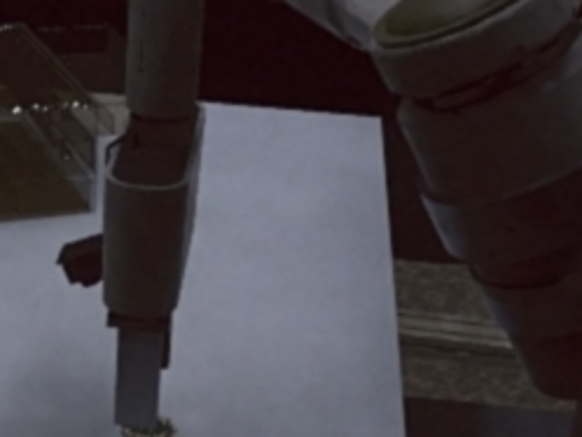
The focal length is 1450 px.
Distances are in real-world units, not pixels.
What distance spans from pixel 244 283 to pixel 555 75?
2.378 feet

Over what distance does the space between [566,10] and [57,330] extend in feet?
2.237

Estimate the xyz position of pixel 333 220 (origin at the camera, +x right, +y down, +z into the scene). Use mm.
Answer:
(37, 2, 1295)

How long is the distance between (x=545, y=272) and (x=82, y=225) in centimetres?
80.4

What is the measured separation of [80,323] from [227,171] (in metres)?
0.333

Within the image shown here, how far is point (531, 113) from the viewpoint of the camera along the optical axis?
0.451 m

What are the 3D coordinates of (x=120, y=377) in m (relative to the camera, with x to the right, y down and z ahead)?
(-0.104, 0.098, 0.883)

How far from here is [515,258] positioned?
1.544 feet

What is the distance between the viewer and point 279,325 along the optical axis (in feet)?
3.639

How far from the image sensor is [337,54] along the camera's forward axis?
8.063ft

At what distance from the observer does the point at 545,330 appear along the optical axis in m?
0.487

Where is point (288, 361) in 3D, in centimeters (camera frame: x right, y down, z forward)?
(-0.2, 10.4, 106.2)

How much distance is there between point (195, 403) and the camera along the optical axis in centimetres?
99.6

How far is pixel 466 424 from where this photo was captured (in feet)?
4.666

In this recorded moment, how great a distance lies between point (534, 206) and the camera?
1.508 feet

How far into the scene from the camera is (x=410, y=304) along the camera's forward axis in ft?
7.980

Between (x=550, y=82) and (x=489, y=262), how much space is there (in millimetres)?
62
